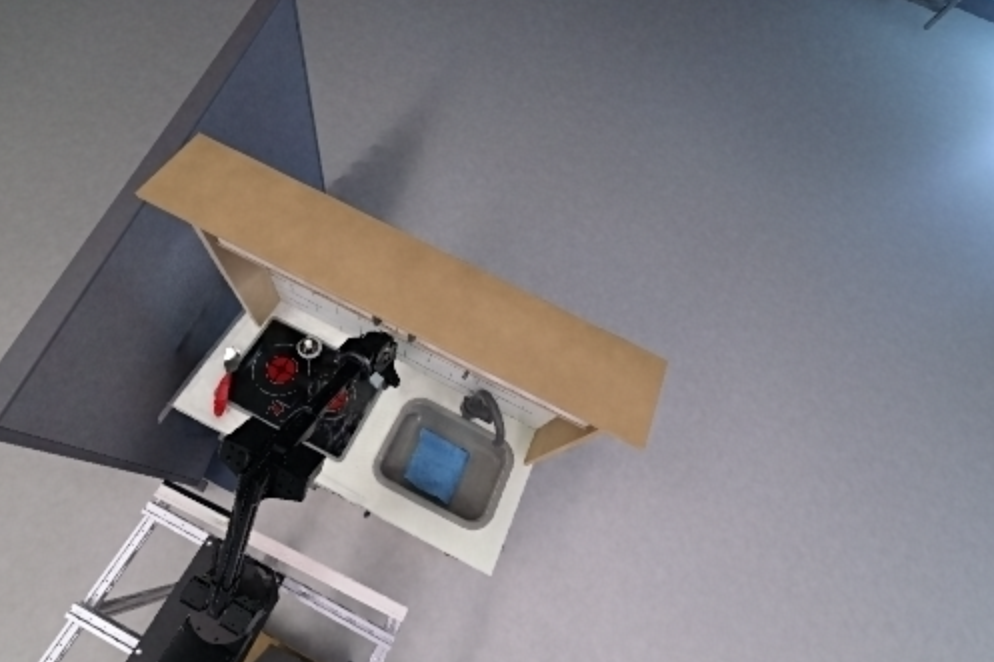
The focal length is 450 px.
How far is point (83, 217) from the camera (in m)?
1.556
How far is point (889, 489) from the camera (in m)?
1.554
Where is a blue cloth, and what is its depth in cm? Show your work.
Position in the image: (433, 465)
Edge pixels: (422, 489), (447, 440)
Size in the image = √((447 - 422)² + (489 - 440)²) = 55 px
Actual size ≈ 11.0 cm
Depth = focal length × actual size / size in the image = 450 × 11.0 / 55 = 90.0 cm
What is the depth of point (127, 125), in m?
1.735
